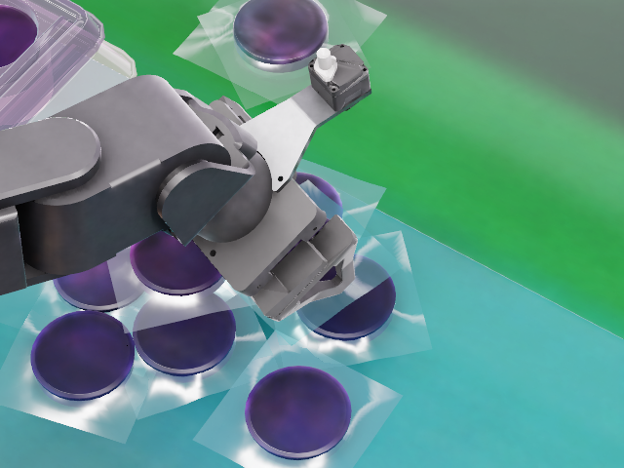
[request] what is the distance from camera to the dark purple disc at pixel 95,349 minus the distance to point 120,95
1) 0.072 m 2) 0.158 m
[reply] 2) 0.158 m
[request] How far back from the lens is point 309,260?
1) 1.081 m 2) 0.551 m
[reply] 1) 1.081 m
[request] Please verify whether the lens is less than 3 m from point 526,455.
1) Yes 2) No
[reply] 1) Yes
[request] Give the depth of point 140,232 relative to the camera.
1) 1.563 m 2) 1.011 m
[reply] 2) 1.011 m
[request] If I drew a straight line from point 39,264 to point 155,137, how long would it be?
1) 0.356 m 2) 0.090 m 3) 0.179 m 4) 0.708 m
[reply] 2) 0.090 m
